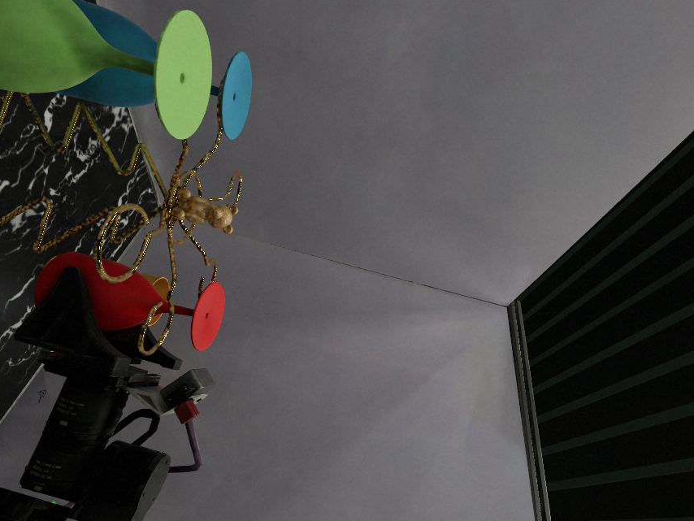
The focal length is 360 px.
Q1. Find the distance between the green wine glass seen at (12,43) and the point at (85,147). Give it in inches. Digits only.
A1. 17.5

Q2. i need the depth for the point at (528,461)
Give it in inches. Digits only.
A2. 28.2

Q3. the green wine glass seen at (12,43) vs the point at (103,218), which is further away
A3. point at (103,218)

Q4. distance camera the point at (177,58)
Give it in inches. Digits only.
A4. 9.0

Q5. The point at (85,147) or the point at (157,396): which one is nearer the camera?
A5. point at (157,396)

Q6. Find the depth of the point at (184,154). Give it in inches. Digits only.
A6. 10.8

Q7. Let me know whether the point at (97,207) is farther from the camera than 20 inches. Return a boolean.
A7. True

